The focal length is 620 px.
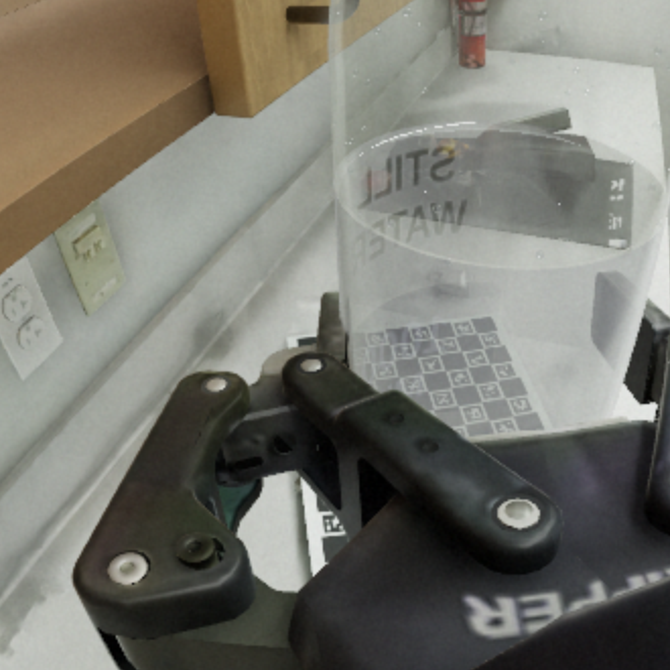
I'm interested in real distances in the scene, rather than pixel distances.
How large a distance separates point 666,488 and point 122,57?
289 millimetres

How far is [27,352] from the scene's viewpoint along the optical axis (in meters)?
0.58

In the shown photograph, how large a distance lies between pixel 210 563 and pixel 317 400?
0.132ft

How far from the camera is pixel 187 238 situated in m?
0.79

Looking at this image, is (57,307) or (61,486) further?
(61,486)

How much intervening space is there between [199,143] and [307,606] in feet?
2.50

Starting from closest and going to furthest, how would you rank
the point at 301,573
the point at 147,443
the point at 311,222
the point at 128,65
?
the point at 147,443 → the point at 128,65 → the point at 301,573 → the point at 311,222

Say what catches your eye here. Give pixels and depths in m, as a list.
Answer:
- water bottle [520, 157]: 0.085 m

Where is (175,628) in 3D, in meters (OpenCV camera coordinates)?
(-0.021, 0.039, 0.074)

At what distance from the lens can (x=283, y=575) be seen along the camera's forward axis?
608 mm

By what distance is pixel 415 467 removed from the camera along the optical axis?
8.5 centimetres

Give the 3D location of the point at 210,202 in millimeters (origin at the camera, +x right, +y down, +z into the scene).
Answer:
(-172, -178, 817)

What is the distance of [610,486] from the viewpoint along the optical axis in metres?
0.08

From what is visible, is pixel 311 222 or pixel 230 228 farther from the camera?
pixel 311 222

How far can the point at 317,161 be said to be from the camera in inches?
41.38

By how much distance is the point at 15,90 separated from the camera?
0.25 metres

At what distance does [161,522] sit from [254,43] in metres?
0.20

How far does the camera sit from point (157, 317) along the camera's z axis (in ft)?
2.51
